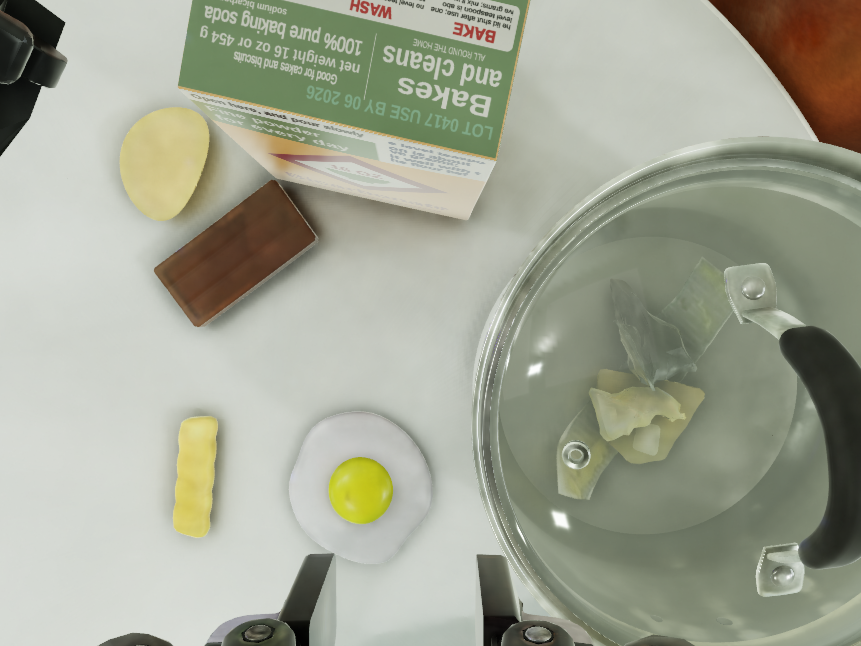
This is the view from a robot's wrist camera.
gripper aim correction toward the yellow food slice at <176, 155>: Left by 4.1 inches, then up by 5.3 inches
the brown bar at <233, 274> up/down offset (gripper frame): Up by 3.2 inches
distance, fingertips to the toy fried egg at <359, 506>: 5.7 inches
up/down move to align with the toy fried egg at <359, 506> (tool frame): Down by 0.9 inches
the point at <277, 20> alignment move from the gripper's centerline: Left by 1.4 inches, then up by 5.7 inches
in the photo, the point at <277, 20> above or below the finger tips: Above
